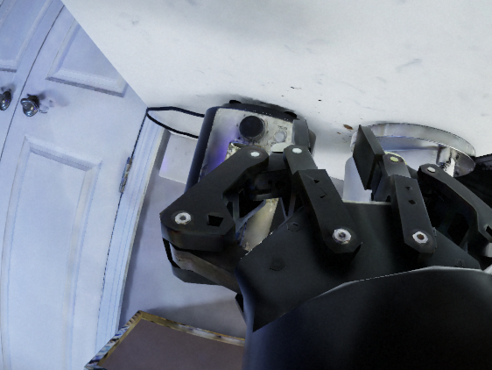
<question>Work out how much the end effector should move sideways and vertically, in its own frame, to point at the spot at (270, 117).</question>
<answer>4.2 cm to the left; 4.6 cm down</answer>
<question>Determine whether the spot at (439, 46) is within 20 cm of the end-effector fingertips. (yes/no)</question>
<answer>yes</answer>
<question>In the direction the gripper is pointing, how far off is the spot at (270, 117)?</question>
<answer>15.0 cm</answer>
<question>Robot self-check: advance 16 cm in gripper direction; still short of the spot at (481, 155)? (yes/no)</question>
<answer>no</answer>
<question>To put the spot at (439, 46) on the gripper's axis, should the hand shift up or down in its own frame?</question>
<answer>up</answer>
